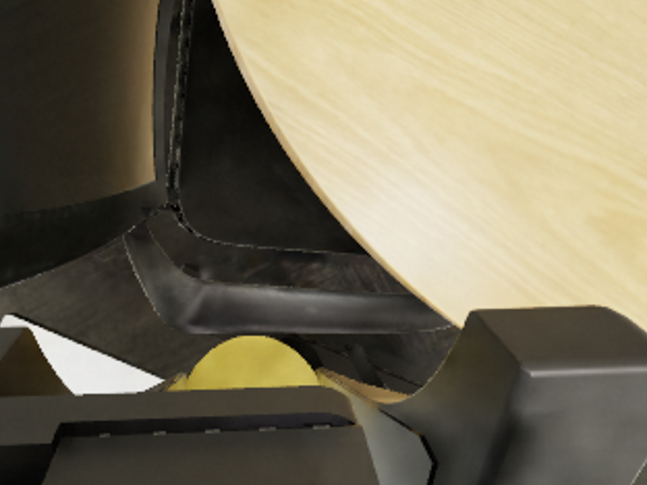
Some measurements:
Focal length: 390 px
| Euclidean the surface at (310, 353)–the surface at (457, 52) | 73.3 cm. |
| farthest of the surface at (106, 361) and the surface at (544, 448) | The surface at (106, 361). |
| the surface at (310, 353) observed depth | 89.5 cm. |
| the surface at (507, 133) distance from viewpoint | 28.2 cm. |
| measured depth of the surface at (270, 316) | 35.1 cm. |
